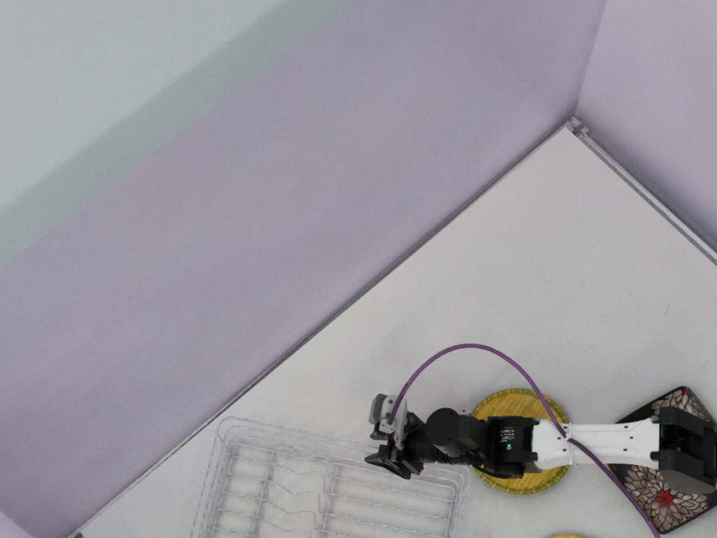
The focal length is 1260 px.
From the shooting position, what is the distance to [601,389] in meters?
2.129

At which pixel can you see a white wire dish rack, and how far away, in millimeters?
(453, 501), 2025 millimeters

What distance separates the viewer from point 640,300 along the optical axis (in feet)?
7.203

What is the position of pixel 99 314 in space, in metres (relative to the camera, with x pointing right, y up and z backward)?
(-0.315, -0.055, -1.531)

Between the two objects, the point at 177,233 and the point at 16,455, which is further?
the point at 16,455

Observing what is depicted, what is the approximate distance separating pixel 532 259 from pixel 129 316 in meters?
0.870

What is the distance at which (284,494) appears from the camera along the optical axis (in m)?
2.057

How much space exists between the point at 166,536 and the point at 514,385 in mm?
630

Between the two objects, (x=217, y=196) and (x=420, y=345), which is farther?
(x=420, y=345)

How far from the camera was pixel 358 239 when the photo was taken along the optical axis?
6.631 feet

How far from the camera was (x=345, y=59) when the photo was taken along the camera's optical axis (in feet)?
4.934

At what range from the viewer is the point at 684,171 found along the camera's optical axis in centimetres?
221.1

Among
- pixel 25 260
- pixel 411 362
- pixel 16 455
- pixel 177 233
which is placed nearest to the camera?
pixel 25 260

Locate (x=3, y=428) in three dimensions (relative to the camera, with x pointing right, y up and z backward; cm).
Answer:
(-44.4, -20.0, -157.1)

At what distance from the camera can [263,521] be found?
6.379 ft

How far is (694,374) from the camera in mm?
2139

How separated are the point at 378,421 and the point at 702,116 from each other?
0.745m

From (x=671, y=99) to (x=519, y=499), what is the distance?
707mm
